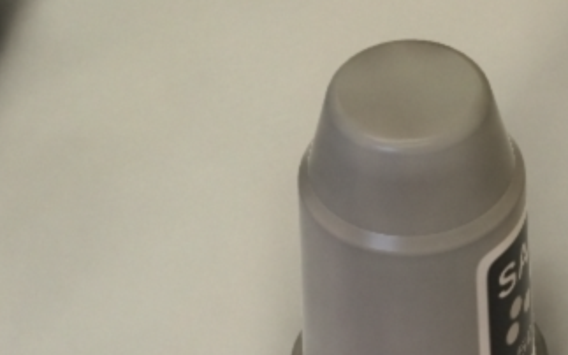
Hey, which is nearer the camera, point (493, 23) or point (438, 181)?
Point (438, 181).
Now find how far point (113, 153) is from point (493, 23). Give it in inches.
3 inches.
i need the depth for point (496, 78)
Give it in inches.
34 inches.
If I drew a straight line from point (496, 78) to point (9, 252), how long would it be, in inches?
4 inches.
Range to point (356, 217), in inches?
30 inches.
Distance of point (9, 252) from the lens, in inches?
33 inches.
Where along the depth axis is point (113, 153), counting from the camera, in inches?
34 inches.
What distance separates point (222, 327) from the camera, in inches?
33 inches.
